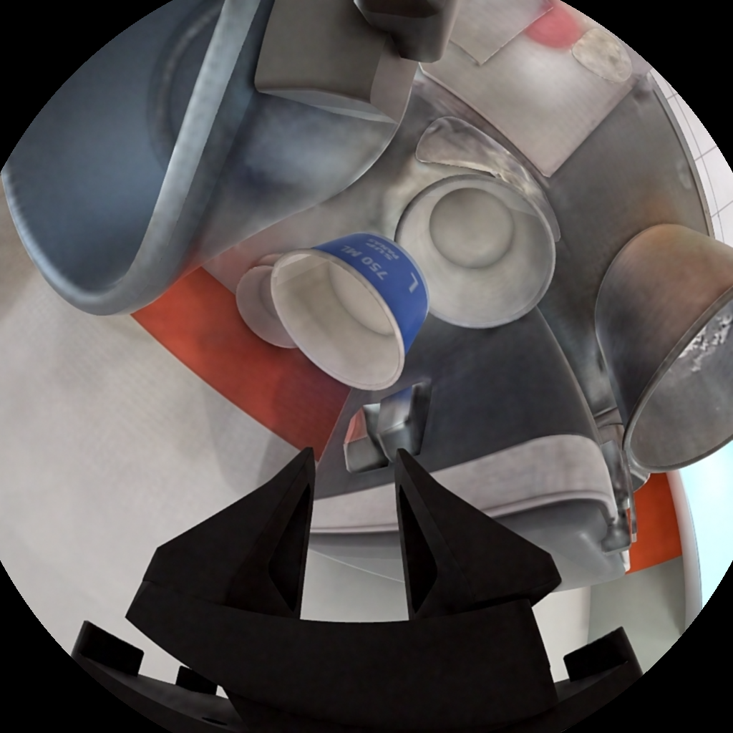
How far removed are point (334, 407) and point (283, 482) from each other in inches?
19.88

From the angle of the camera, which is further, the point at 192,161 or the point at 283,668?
the point at 192,161

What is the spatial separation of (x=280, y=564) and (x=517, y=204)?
0.28m

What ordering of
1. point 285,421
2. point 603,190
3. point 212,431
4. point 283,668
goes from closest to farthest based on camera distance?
point 283,668
point 603,190
point 212,431
point 285,421

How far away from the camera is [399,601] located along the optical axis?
1.451 ft

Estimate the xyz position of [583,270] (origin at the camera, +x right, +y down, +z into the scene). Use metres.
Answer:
(0.323, -0.144, 0.324)

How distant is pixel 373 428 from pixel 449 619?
20.8cm

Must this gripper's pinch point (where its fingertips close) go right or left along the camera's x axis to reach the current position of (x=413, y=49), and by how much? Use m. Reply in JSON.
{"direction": "right", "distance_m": 0.019}

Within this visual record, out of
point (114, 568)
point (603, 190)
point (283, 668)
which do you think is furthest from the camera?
point (603, 190)

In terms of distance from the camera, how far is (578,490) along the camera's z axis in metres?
0.10

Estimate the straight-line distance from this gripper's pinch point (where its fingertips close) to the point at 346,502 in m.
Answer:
0.14

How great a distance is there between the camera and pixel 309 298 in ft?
0.88

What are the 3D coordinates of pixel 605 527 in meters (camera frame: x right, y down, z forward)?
(0.154, 0.104, 0.117)

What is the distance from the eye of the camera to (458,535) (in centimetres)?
5.0

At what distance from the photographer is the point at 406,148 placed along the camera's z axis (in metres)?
0.29

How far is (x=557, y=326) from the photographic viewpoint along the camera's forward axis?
399 mm

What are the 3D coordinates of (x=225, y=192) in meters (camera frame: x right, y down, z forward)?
(-0.057, -0.070, 0.091)

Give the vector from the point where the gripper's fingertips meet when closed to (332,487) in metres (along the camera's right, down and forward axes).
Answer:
(-0.029, 0.082, 0.152)

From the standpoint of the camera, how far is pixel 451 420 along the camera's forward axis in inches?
8.01

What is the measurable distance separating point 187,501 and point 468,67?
25.78 inches

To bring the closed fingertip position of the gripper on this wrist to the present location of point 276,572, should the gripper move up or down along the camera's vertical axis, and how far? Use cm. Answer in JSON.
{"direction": "down", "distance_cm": 3.2}

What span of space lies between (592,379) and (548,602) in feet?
4.05

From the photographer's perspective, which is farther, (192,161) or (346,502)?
(346,502)

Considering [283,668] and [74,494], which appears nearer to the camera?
[283,668]

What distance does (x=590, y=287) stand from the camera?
0.34m

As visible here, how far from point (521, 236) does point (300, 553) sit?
1.017 feet

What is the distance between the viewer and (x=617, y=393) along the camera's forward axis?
10.89 inches
